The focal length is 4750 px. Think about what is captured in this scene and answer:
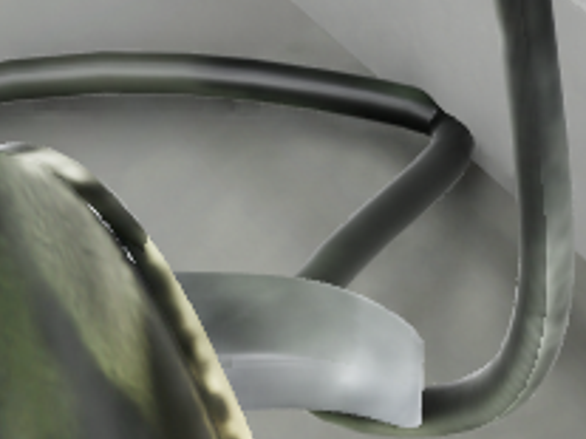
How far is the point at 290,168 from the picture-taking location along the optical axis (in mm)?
679

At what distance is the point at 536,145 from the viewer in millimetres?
507

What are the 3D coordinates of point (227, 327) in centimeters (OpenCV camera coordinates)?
(-0.5, 0.8, 34.7)

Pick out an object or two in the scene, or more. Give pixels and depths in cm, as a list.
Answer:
- dark grey cable (372,236): 62.8 cm

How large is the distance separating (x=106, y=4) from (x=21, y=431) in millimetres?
368

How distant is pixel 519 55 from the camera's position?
1.638ft

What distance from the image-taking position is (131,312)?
32.2 cm

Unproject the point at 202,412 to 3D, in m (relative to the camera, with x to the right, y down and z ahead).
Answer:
(-0.006, 0.013, 0.318)

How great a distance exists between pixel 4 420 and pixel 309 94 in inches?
13.46

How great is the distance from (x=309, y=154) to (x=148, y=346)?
0.360m

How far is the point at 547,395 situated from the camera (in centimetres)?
64.4

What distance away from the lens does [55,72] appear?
2.240 ft

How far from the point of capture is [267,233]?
0.669 metres

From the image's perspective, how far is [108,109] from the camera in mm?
689
